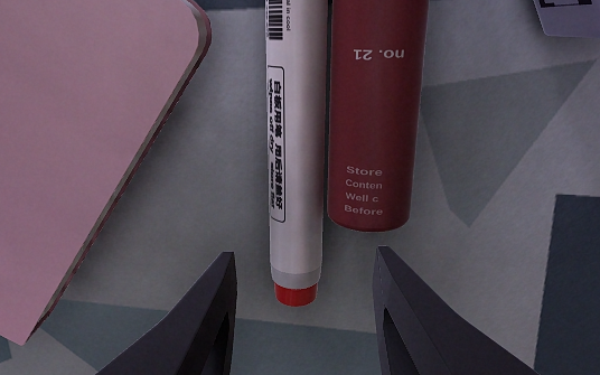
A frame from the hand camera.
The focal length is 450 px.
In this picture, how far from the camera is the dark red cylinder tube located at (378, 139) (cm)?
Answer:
Around 10.6 centimetres.
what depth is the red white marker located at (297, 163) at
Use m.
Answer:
0.115 metres or so.
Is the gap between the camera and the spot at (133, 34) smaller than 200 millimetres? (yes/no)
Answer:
Yes.
